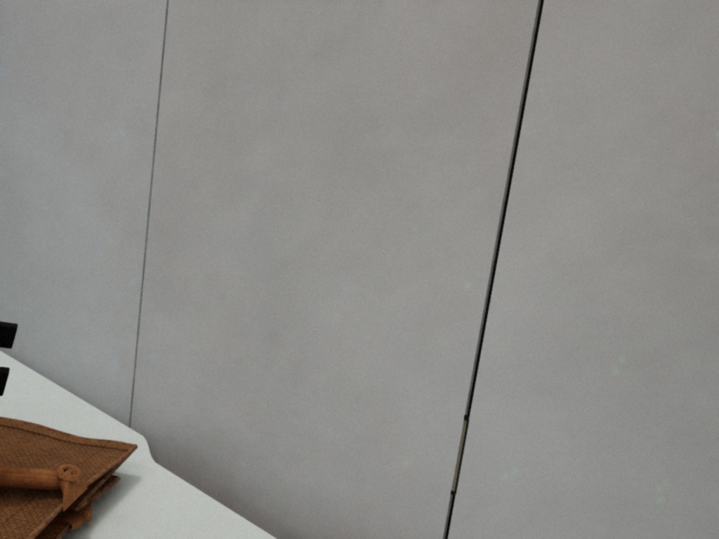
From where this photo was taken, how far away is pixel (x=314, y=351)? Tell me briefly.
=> The distance from the camera to pixel (x=314, y=351) is 485 millimeters.
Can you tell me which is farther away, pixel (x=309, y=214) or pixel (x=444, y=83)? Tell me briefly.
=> Of the two, pixel (x=309, y=214) and pixel (x=444, y=83), the farther is pixel (x=309, y=214).
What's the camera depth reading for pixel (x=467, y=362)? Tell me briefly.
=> Pixel (x=467, y=362) is at a depth of 405 millimeters.
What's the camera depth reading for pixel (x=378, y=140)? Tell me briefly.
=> In camera coordinates, pixel (x=378, y=140) has a depth of 441 millimeters.
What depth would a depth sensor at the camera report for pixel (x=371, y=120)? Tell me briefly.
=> Measured from the camera, pixel (x=371, y=120) is 444 millimeters away.
